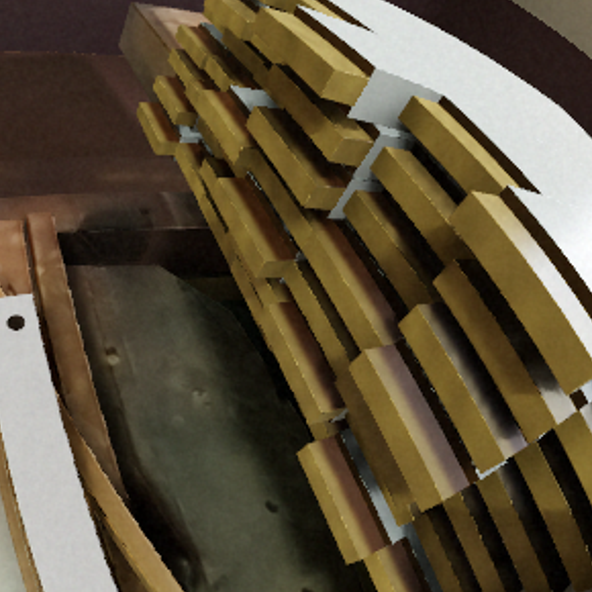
[request] For my depth test, please say which of the point at 305,174 and the white side rail near 35,476 is the farther object.
A) the white side rail near 35,476
B) the point at 305,174
[reply] A
[request] What's the camera depth reading for the wood strip near 158,584?
A) 5.7 inches
B) 11.3 inches
[reply] A
[request] how far away is the point at 78,223 from the camera in this shot
A) 11.4 inches
B) 5.4 inches
[reply] A
[request] Judging by depth only, is the point at 86,317 nearer to the viewer than the point at 76,529?
A) Yes
B) No
[reply] B
[request] Can you tell me which is farther away, the point at 490,546 or the point at 154,509?
A) the point at 490,546
B) the point at 154,509
[reply] B
[request] Tell me how far into the scene the point at 301,13 sits, measured from the camera.
A) 1.2 inches
B) 2.9 inches
C) 1.9 inches
D) 4.4 inches
[reply] B
[request] What distance is there between the wood strip near 158,584 and the white side rail near 35,476?
A) 2.3 inches
B) 4.9 inches
C) 21.8 inches
D) 10.4 inches
[reply] A
